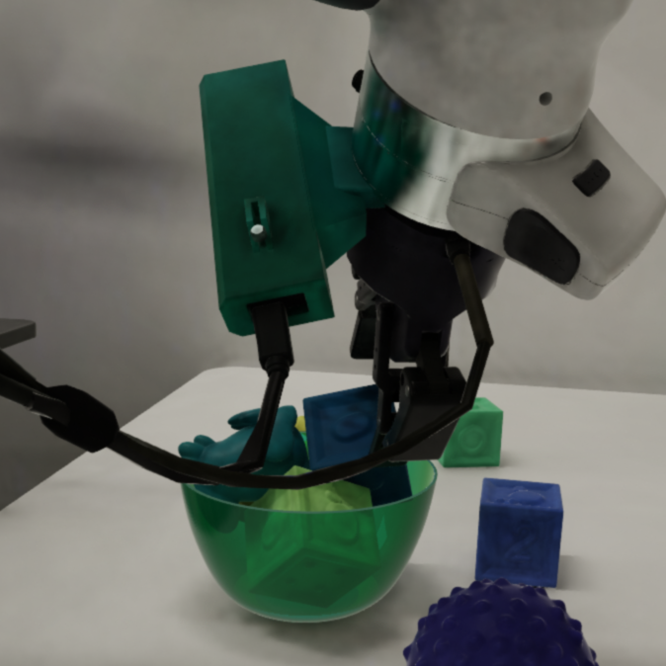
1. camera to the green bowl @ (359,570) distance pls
The camera is 46.6cm from the green bowl @ (359,570).
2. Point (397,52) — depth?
Roughly 31.9cm from the viewpoint.
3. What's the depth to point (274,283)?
Somewhere near 31.9cm.
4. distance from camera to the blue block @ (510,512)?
Estimated at 54.6cm.
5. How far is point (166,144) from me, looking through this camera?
Close to 118.0cm.
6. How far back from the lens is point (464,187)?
Point (464,187) sits about 33.0cm away.
